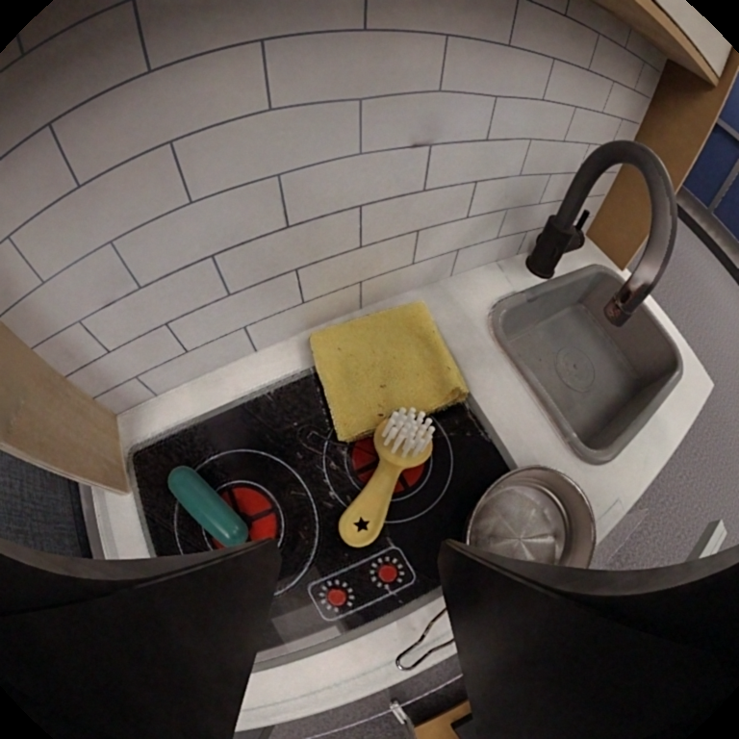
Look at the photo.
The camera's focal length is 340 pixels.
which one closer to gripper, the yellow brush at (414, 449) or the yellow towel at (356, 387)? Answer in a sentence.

Of the yellow brush and the yellow towel, the one the claw is nearest to is the yellow brush.

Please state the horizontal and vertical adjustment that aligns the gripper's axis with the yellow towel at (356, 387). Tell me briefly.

You'd move 0.006 m left and 0.018 m down.

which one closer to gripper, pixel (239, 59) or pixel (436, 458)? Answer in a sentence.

Of pixel (239, 59) and pixel (436, 458), the one the claw is nearest to is pixel (436, 458).

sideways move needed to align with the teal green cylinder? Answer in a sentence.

The left-right offset of the teal green cylinder with respect to the end effector is 0.113 m left.

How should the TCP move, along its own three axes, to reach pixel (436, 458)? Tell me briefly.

You'd move 0.051 m right, 0.057 m down and 0.125 m forward.

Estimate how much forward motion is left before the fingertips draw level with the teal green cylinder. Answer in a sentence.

Along the tool axis, the teal green cylinder sits beyond the tool tip by 0.084 m.

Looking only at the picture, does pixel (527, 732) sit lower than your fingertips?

Yes.

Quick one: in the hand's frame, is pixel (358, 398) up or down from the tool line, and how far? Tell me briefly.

The gripper should go 0.024 m down.

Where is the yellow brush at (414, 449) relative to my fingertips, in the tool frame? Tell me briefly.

It's 0.033 m right, 0.042 m down and 0.116 m forward.

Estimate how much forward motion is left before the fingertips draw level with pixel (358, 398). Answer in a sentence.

Measured along the approach axis, the fingertips are short of pixel (358, 398) by 0.155 m.

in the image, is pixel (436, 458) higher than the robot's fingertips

Yes.

